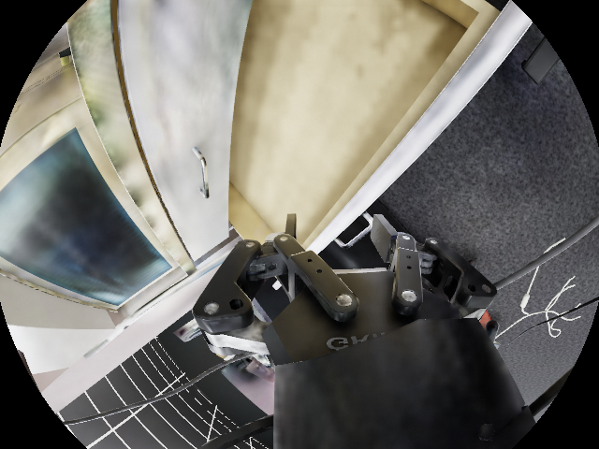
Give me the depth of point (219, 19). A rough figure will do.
About 14 centimetres.
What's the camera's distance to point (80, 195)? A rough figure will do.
About 20 centimetres.
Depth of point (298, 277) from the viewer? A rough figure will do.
About 10 centimetres.
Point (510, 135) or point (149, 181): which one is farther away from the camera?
Point (510, 135).
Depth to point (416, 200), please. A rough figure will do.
About 86 centimetres.
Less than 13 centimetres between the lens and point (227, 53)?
Nope.
